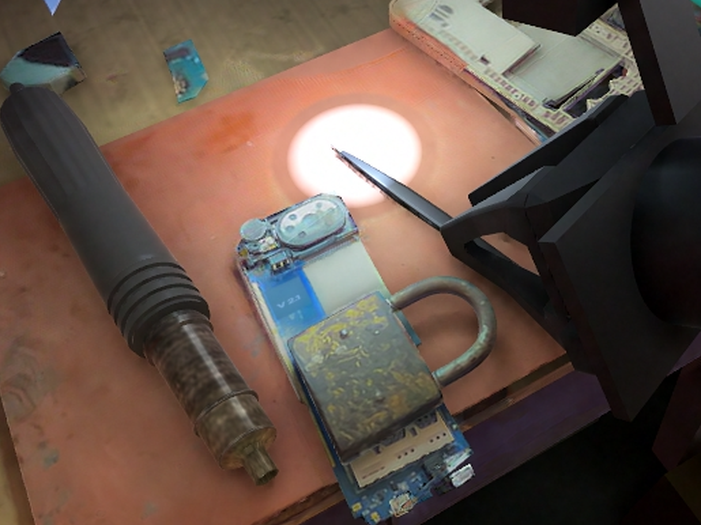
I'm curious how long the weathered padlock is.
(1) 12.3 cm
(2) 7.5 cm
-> (2) 7.5 cm
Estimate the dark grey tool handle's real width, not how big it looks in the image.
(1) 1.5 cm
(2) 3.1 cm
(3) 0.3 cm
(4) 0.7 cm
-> (2) 3.1 cm
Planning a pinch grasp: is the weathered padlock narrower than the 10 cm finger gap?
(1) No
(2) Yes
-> (2) Yes
